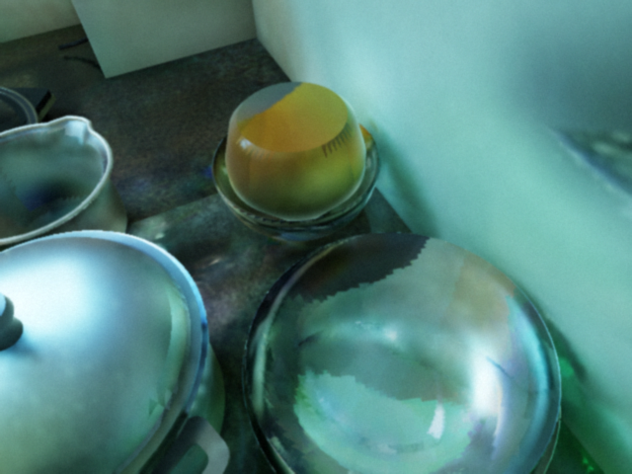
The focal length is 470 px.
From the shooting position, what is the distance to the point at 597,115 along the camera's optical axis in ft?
0.914

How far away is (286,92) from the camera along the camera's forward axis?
0.518 metres

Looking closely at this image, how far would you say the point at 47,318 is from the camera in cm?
30.8

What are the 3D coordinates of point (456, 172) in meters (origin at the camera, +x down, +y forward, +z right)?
(-0.061, 0.436, 0.132)

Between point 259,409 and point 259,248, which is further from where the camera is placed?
point 259,248

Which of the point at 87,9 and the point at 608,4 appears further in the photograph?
the point at 87,9

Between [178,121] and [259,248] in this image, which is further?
[178,121]

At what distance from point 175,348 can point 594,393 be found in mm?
327

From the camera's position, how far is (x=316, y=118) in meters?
0.486

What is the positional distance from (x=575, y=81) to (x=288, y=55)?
1.781 feet

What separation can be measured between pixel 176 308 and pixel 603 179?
0.300 metres

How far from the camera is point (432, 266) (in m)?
0.433

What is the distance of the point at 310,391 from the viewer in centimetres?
39.2

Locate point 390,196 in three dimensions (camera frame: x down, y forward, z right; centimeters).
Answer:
(-5.2, 58.8, 9.4)

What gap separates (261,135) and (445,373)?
28.7 cm

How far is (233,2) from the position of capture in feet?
2.654

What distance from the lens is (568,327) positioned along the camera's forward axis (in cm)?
37.1

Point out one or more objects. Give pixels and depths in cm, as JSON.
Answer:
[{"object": "steel pot", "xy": [195, 430], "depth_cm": 31.8}, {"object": "amber-yellow container", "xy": [298, 154], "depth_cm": 45.6}, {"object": "round metal container", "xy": [468, 364], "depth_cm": 40.5}, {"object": "black induction cooker", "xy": [39, 103], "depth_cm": 70.7}]
